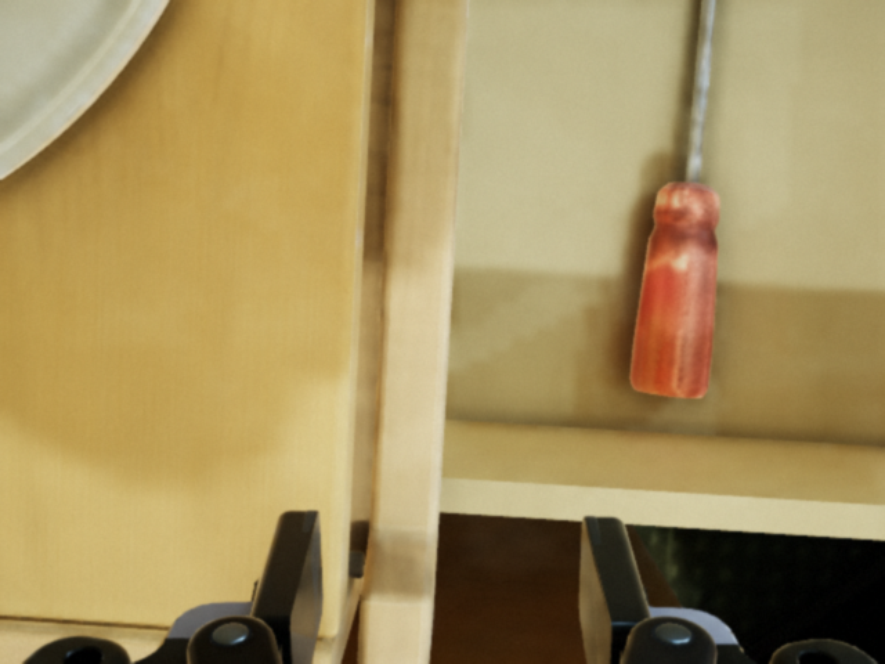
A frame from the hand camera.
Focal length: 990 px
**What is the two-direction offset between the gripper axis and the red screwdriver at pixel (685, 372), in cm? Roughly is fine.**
Right by 10 cm, down by 4 cm.

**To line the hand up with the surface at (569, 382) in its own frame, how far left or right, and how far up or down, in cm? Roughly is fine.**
Right by 5 cm, down by 6 cm.

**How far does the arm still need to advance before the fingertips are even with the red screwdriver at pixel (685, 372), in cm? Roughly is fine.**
21 cm.

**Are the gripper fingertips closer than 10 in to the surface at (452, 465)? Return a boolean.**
True

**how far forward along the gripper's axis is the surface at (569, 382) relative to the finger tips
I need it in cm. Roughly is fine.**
24 cm.

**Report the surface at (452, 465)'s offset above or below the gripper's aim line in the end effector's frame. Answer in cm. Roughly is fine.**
Down by 6 cm.

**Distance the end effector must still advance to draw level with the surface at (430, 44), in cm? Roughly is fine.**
12 cm.

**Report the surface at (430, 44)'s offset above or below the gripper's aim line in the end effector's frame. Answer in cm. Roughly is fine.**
Up by 9 cm.

